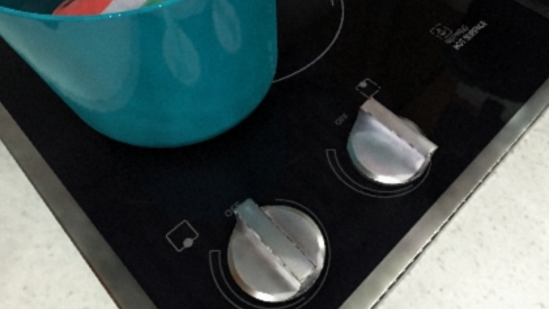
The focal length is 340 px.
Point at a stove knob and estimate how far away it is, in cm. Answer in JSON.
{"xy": [279, 249], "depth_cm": 12.8}
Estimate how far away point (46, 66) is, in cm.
11.8
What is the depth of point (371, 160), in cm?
16.5
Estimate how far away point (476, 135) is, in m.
0.180
